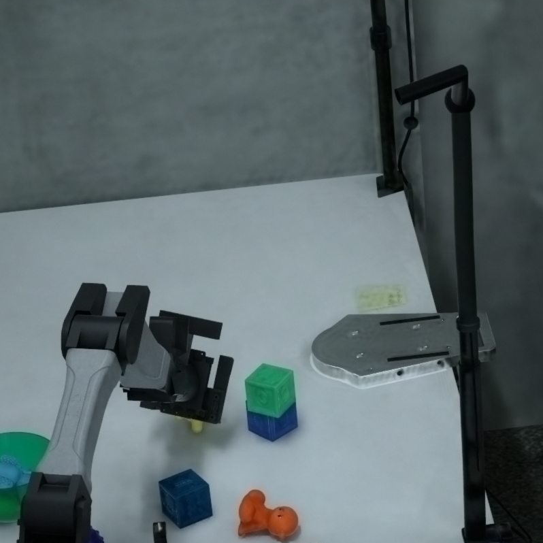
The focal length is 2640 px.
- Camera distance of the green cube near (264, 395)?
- 12.7 ft
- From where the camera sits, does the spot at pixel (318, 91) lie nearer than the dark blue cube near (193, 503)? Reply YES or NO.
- NO
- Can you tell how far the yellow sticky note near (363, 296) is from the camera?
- 14.0 ft
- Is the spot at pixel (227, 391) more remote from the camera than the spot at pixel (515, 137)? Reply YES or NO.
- NO
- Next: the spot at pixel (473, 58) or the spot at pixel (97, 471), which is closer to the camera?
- The spot at pixel (97, 471)
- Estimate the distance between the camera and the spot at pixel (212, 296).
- 14.2 ft
